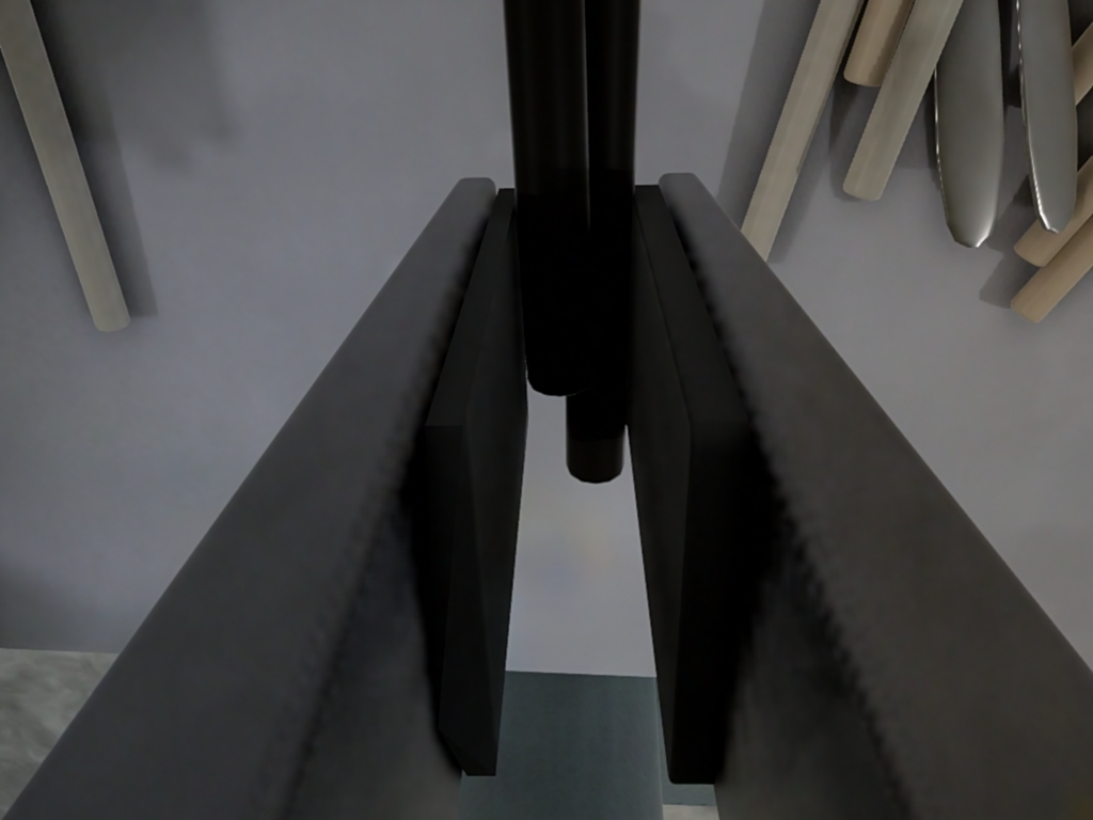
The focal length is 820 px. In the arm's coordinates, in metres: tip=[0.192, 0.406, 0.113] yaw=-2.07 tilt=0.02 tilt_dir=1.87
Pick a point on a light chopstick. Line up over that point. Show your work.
Light chopstick: pixel (26, 75)
Spot straight below the gripper: (579, 148)
Offset right in the image ≈ -0.104 m
Offset up in the image ≈ 0.017 m
Image right, in the arm's axes = (cos(yaw), sin(yaw)) = (cos(-2.07), sin(-2.07)) = (-0.479, -0.878)
Image up, in the arm's axes = (-sin(yaw), cos(yaw)) = (0.878, -0.479)
Move = offset right × image right + offset up × image up = -0.104 × (-0.479, -0.878) + 0.017 × (0.878, -0.479) = (0.065, 0.083) m
Goal = tip + move = (0.192, 0.406) + (0.065, 0.083) = (0.257, 0.489) m
Length of the move = √(0.065² + 0.083²) = 0.105 m
Already lined up (within 0.02 m)? 0.105 ≥ 0.02, so no
